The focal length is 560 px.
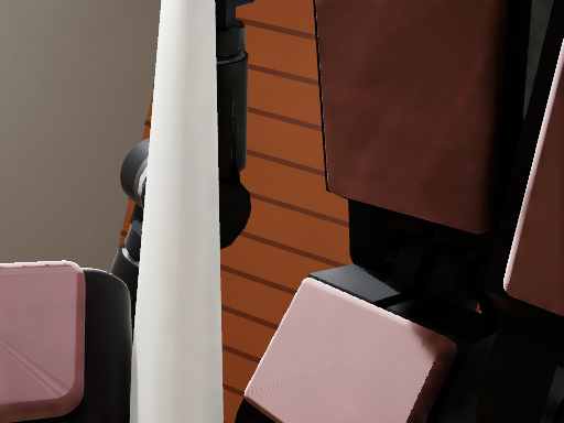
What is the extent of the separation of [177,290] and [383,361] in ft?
0.11

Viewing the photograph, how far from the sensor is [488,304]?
2.82 inches

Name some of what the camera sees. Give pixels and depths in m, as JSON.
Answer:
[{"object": "white tube", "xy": [179, 313], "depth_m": 0.081}]

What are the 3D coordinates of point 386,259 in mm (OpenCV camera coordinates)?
(16, 7, 85)

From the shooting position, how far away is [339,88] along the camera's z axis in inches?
2.71

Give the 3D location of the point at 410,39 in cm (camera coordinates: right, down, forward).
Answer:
(1.4, -1.8, 5.9)

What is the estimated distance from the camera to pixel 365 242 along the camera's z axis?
8.5 centimetres

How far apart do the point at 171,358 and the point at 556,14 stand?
61 mm

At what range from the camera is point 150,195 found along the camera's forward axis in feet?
0.32

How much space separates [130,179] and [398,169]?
0.67m

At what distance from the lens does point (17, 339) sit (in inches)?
2.78

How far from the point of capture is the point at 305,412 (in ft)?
0.22

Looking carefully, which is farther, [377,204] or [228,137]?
[228,137]

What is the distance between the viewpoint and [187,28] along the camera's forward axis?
4.85 inches

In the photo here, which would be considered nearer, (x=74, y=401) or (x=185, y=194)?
(x=74, y=401)

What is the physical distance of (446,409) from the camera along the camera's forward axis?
0.203ft

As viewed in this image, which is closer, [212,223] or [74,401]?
[74,401]

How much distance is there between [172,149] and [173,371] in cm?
4.2
